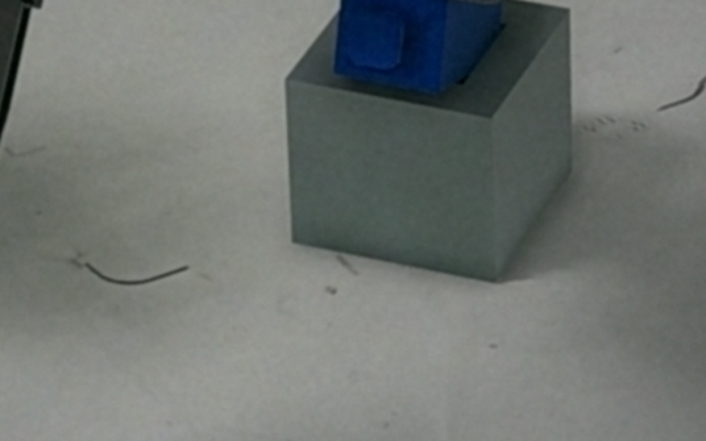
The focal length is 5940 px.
pixel (212, 90) depth value = 2.57 meters
distance between pixel (598, 400) and pixel (102, 169) = 0.27 meters
camera depth of pixel (542, 86) = 2.44 meters
pixel (677, 253) z distance from camera = 2.45 meters
camera-to-pixel (75, 3) distance = 2.63 meters
